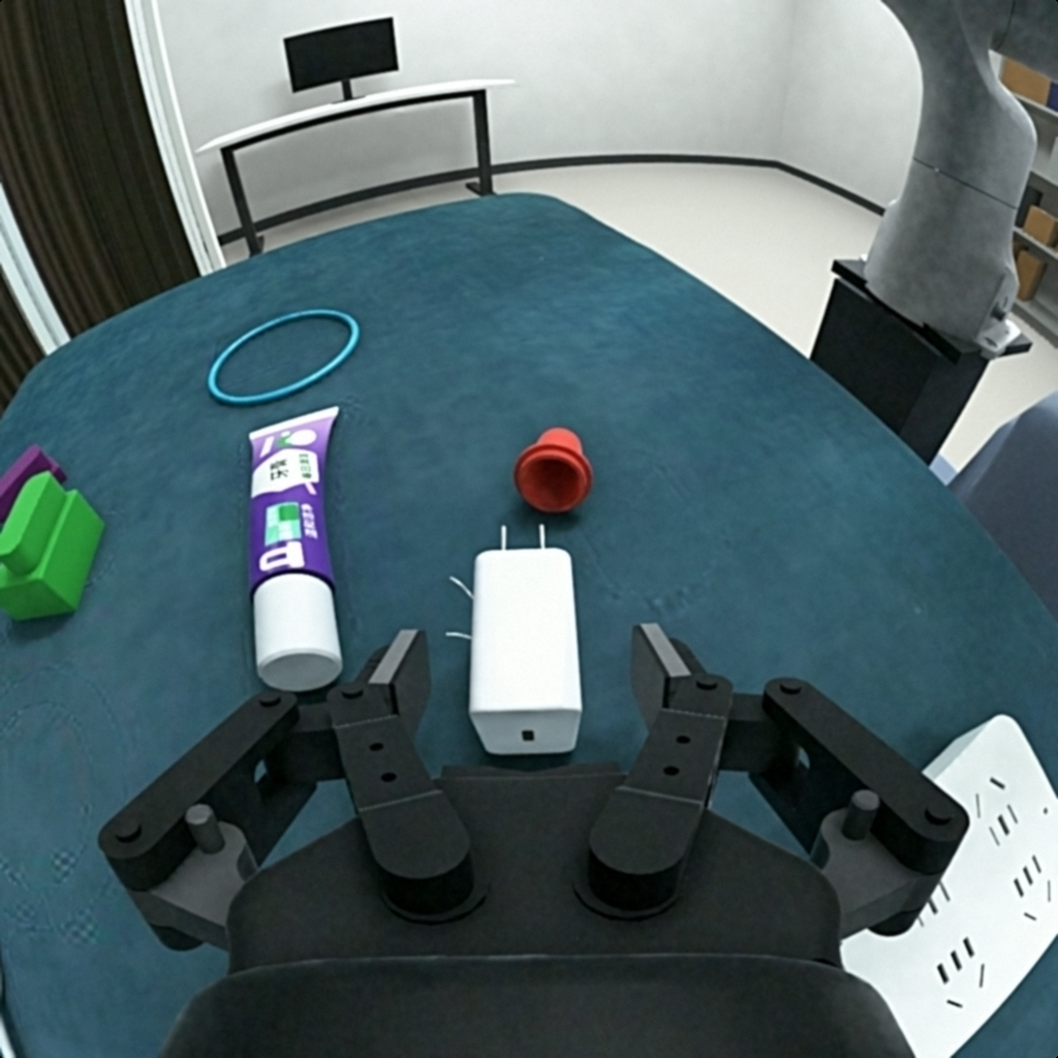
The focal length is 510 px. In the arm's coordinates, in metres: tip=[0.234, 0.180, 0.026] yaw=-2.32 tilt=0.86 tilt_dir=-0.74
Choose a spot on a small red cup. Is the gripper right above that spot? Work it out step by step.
Small red cup: at (569, 480)
Where the gripper would land: (533, 697)
Gap right in the picture ≈ 0.019 m
Gap up in the picture ≈ 0.098 m
Picture right, in the arm's axes = (cos(yaw), sin(yaw)) = (cos(-2.32), sin(-2.32)) = (-0.681, -0.732)
Picture up, in the arm's axes = (-sin(yaw), cos(yaw)) = (0.732, -0.681)
Move = gap right · picture right + gap up · picture up = 0.019 · (-0.681, -0.732) + 0.098 · (0.732, -0.681) = (0.059, -0.081) m
Goal = tip + move = (0.234, 0.180) + (0.059, -0.081) = (0.293, 0.099) m
Distance to move = √(0.059² + (-0.081)²) = 0.100 m
Lined up (within 0.02 m)? 0.100 ≥ 0.02, so no
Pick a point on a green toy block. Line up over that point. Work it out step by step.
Green toy block: at (37, 524)
Where the gripper would land: (533, 697)
Gap right in the picture ≈ -0.251 m
Gap up in the picture ≈ 0.056 m
Picture right, in the arm's axes = (cos(yaw), sin(yaw)) = (cos(-2.32), sin(-2.32)) = (-0.681, -0.732)
Picture up, in the arm's axes = (-sin(yaw), cos(yaw)) = (0.732, -0.681)
Move = gap right · picture right + gap up · picture up = -0.251 · (-0.681, -0.732) + 0.056 · (0.732, -0.681) = (0.212, 0.146) m
Goal = tip + move = (0.234, 0.180) + (0.212, 0.146) = (0.446, 0.326) m
Distance to move = √(0.212² + 0.146²) = 0.257 m
Lined up already (within 0.02 m)? 0.257 ≥ 0.02, so no
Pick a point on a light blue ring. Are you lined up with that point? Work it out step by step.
Light blue ring: at (354, 332)
Where the gripper would land: (533, 697)
Gap right in the picture ≈ -0.119 m
Gap up in the picture ≈ 0.253 m
Picture right, in the arm's axes = (cos(yaw), sin(yaw)) = (cos(-2.32), sin(-2.32)) = (-0.681, -0.732)
Picture up, in the arm's axes = (-sin(yaw), cos(yaw)) = (0.732, -0.681)
Move = gap right · picture right + gap up · picture up = -0.119 · (-0.681, -0.732) + 0.253 · (0.732, -0.681) = (0.266, -0.085) m
Goal = tip + move = (0.234, 0.180) + (0.266, -0.085) = (0.500, 0.095) m
Distance to move = √(0.266² + (-0.085)²) = 0.279 m
Lined up (within 0.02 m)? 0.279 ≥ 0.02, so no
